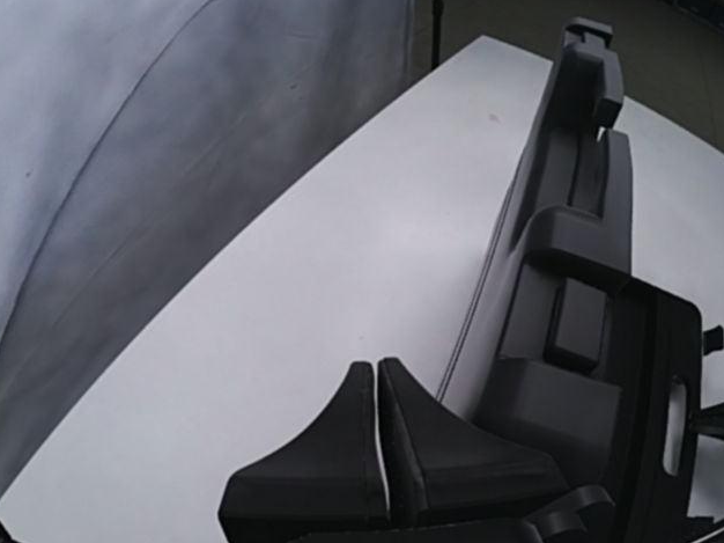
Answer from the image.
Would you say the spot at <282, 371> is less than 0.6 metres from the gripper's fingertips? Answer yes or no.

Yes.

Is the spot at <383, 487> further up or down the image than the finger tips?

The spot at <383, 487> is further down in the image.

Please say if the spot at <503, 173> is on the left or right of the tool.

The spot at <503, 173>? right.

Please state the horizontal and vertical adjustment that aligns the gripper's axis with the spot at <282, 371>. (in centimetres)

Move 6.8 centimetres left and 10.8 centimetres down.

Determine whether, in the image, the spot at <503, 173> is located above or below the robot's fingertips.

The spot at <503, 173> appears above the robot's fingertips in the image.

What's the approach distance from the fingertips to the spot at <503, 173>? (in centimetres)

37.2 centimetres more.

